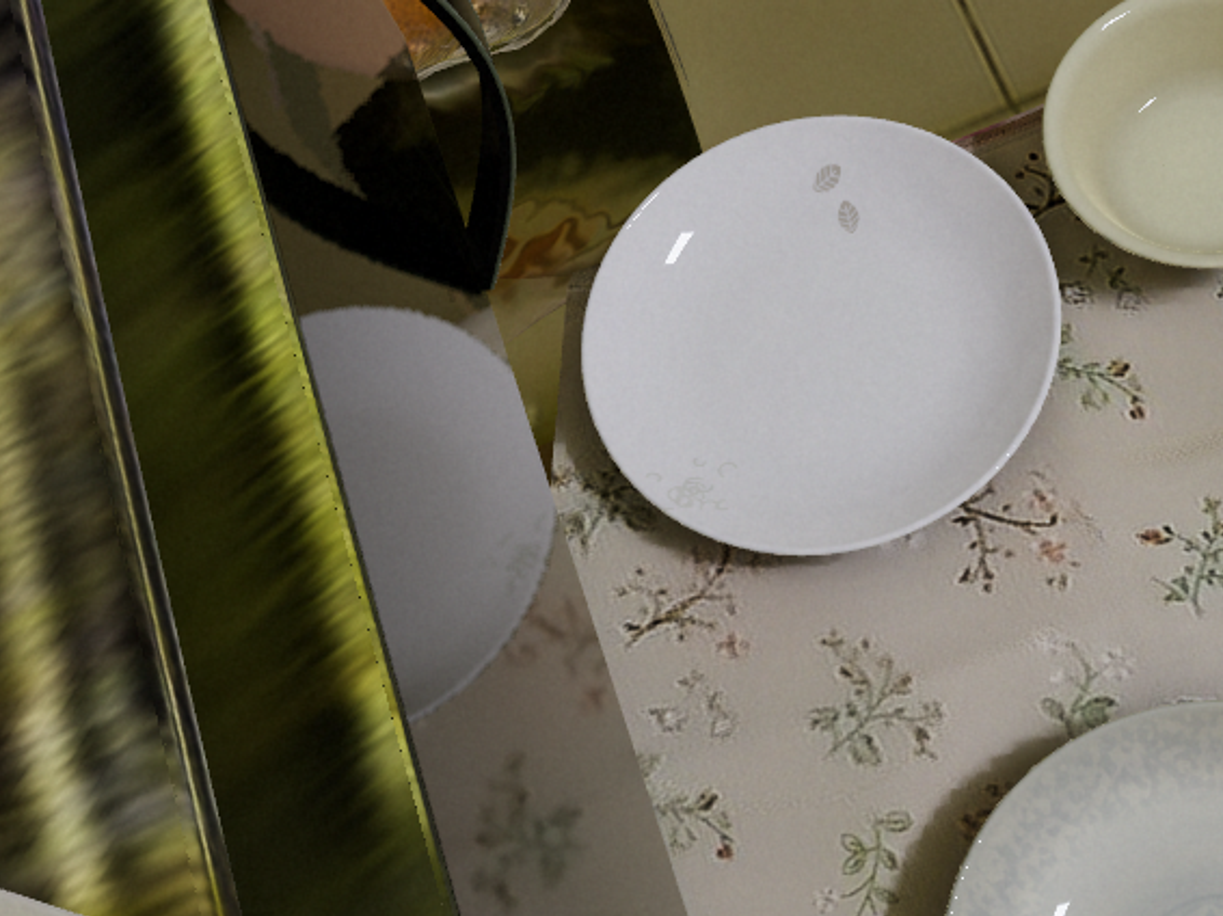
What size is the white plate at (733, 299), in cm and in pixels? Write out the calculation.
True size ≈ 16.8 cm
Opposite edges: (581, 335), (1060, 335)
Apparent size = 1060 - 581 = 479 px
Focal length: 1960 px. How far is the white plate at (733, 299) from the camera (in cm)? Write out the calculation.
Depth = focal length · true size / apparent size = 1960 · 16.8 / 479 = 68.7 cm
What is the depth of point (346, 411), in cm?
36.8
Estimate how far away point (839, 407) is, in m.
0.692
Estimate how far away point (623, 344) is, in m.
0.710
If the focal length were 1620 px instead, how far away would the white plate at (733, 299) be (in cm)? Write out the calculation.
Depth = focal length · true size / apparent size = 1620 · 16.8 / 479 = 56.8 cm
